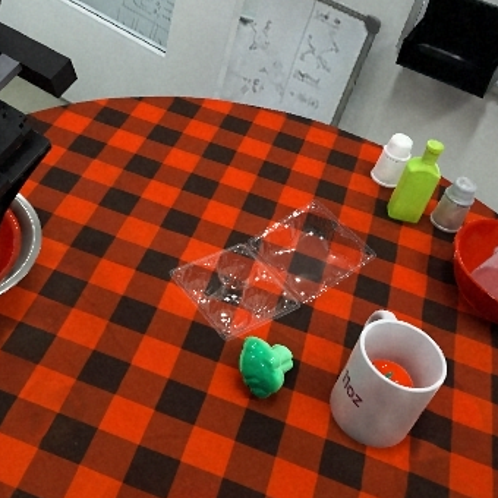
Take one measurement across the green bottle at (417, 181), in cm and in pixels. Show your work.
Physical span ≈ 4.6 cm
Endpoints: (401, 173), (434, 189)
Span in the image = √((434 - 401)² + (189 - 173)²) = 37 px
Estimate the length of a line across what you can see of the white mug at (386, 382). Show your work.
Physical span ≈ 12.3 cm
Endpoints: (354, 439), (418, 328)
Span in the image = √((418 - 354)² + (439 - 328)²) = 128 px
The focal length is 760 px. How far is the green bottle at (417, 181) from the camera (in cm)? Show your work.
Depth = focal length × physical span / span in the image = 760 × 4.6 / 37 = 94.5 cm
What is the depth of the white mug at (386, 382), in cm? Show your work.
Depth = focal length × physical span / span in the image = 760 × 12.3 / 128 = 73.0 cm
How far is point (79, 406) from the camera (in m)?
0.71
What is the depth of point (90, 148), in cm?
101.5
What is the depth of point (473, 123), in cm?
180.5
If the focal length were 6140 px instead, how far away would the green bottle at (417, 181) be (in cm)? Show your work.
Depth = focal length × physical span / span in the image = 6140 × 4.6 / 37 = 763.4 cm
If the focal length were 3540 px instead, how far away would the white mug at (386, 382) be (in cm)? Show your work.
Depth = focal length × physical span / span in the image = 3540 × 12.3 / 128 = 340.2 cm
